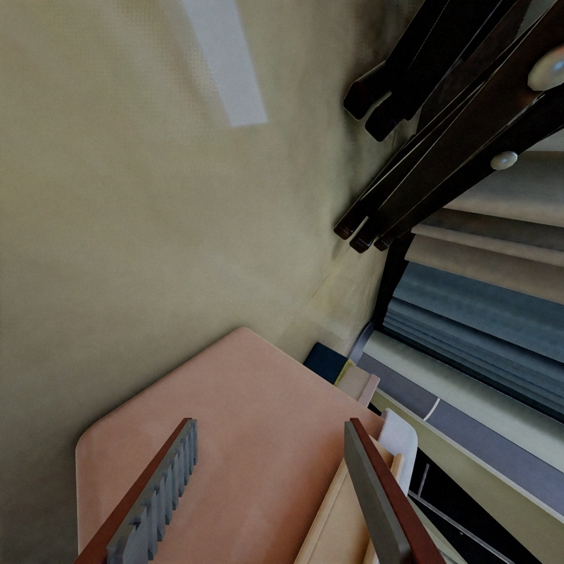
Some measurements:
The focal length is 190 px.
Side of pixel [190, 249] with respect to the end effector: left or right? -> My answer: left.
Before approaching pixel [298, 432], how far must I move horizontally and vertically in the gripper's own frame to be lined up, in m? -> Go 0.017m to the right and 0.035m down.
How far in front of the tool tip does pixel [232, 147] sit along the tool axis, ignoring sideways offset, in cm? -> 5.9cm or so.
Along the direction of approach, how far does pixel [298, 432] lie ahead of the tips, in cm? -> Around 4.3cm forward.
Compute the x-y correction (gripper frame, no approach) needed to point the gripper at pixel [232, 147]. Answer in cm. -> The gripper should go 3.1cm to the left and 17.1cm up.
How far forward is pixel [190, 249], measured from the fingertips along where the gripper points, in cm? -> Something like 6.2cm.
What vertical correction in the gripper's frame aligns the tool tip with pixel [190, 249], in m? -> The up/down offset of pixel [190, 249] from the tool axis, in the gripper's own frame, is 0.095m up.
